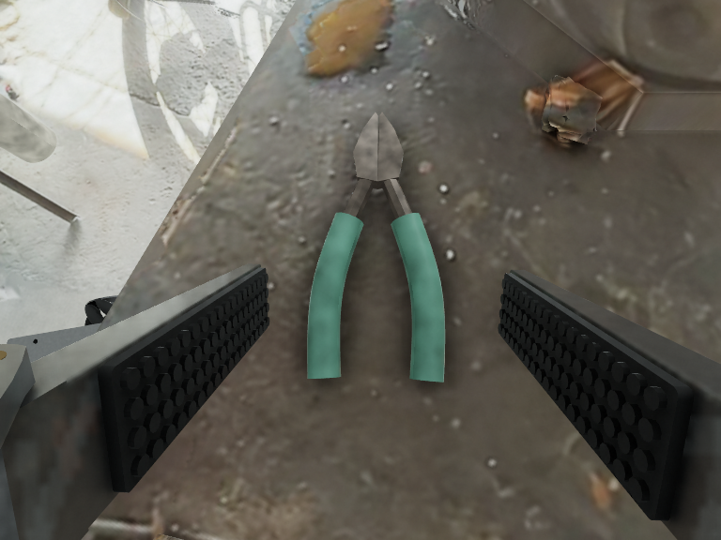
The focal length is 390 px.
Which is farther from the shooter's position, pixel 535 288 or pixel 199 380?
pixel 535 288

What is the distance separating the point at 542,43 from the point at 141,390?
0.202 meters

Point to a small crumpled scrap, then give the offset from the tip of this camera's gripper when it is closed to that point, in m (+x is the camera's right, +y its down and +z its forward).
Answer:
[566,106], offset (0.084, -0.081, 0.042)

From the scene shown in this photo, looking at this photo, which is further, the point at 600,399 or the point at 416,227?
the point at 416,227

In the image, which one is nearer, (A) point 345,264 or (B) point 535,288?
(B) point 535,288

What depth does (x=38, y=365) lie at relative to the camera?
0.172 ft

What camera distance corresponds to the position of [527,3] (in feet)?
0.549

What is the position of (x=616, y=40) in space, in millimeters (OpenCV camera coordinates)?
(106, -95, 161)

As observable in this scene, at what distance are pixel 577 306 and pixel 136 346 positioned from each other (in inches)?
3.32

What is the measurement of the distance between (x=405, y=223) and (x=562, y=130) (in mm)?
83

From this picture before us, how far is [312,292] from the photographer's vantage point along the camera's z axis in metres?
0.158

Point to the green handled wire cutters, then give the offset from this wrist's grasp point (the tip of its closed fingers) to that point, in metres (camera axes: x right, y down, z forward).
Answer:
[413,228], offset (0.014, -0.025, 0.027)

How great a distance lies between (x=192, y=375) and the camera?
7.7 centimetres

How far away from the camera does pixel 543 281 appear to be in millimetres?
105

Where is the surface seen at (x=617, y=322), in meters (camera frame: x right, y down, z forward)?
(0.048, 0.010, 0.073)

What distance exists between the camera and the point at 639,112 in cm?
16.7

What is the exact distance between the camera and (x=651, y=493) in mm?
54

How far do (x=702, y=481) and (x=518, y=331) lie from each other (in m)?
0.057

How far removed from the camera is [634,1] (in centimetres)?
16.5
